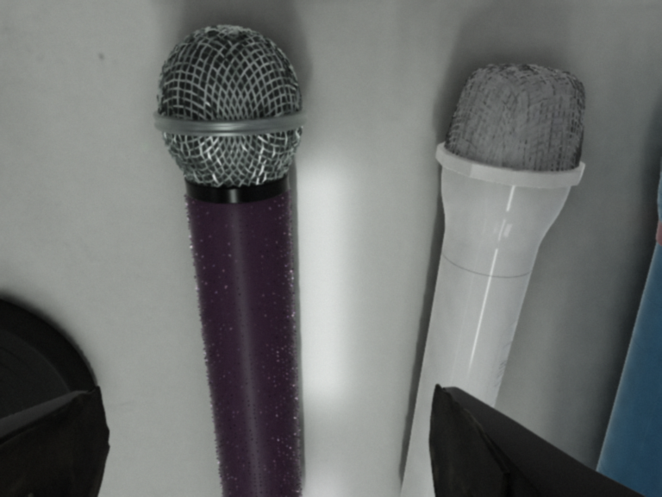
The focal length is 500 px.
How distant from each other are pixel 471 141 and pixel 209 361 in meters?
0.13

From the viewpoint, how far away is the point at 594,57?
192 millimetres

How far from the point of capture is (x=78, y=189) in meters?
0.21

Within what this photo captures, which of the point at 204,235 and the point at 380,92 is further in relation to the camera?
the point at 380,92

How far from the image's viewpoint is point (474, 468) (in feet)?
0.23

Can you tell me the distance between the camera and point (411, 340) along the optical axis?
237 millimetres

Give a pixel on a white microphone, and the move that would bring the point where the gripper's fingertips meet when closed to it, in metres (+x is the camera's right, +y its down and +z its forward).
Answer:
(494, 161), offset (0.064, -0.060, 0.067)

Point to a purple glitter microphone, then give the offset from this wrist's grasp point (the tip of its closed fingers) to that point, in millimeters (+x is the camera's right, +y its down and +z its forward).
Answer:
(213, 72), offset (-24, -85, 56)

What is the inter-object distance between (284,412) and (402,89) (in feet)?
0.46

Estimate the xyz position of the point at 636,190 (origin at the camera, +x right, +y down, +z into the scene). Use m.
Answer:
(0.129, -0.025, 0.211)

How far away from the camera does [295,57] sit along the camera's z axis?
192mm

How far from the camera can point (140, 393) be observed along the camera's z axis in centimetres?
24.8

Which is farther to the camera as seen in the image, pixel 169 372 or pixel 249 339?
pixel 169 372

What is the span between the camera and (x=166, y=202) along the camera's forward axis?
213mm

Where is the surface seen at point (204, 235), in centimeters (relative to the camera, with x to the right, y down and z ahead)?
(-4.4, -0.5, 17.4)

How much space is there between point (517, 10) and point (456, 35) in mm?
24

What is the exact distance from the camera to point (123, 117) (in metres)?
0.20

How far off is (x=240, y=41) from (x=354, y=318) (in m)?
0.13
